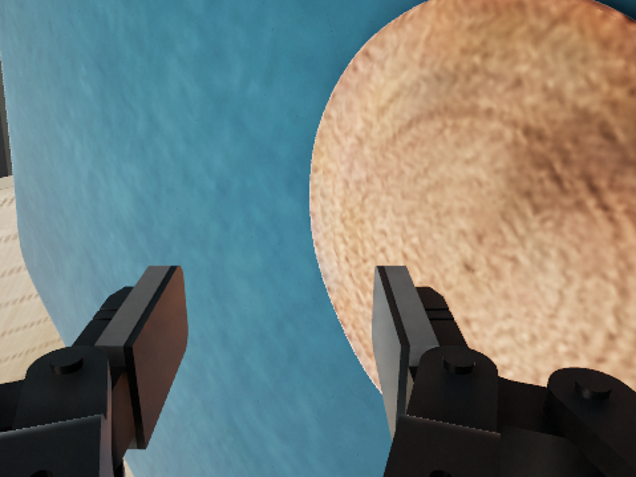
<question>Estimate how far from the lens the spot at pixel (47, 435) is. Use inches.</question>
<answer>2.6</answer>
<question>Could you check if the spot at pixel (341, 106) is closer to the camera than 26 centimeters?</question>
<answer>Yes.</answer>
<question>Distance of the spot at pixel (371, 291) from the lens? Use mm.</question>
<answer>211</answer>
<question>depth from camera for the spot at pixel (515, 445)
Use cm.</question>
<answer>8.5</answer>
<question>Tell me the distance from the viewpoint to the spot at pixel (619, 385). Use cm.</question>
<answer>8.5</answer>
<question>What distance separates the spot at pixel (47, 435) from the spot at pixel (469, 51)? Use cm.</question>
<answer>13.3</answer>
